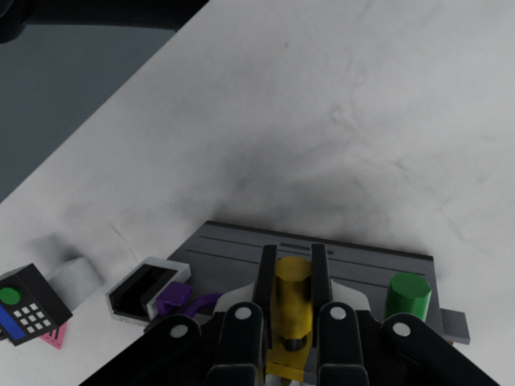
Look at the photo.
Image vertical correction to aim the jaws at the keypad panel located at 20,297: down
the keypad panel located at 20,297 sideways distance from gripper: 20.8 cm left
